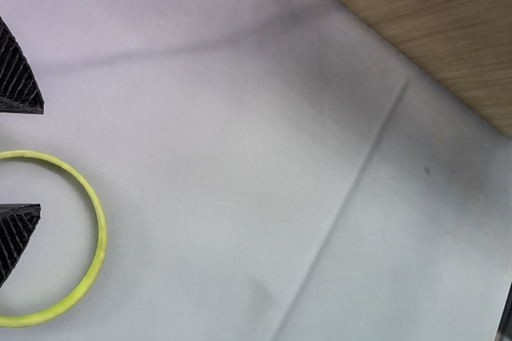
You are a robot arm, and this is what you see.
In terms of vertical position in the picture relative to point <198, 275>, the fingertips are further up.
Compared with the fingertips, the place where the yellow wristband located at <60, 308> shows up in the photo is lower.
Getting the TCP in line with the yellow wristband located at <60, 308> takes 0.1 cm to the right and 5.9 cm down.
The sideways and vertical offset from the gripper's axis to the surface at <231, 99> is 6.4 cm to the right and 2.8 cm up.
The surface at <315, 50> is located 16.5 cm from the end effector's fingertips.
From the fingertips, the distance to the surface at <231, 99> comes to 11.6 cm.
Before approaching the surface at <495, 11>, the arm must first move 17.9 cm to the right and 6.3 cm up.
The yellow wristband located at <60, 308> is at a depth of 23.3 cm.
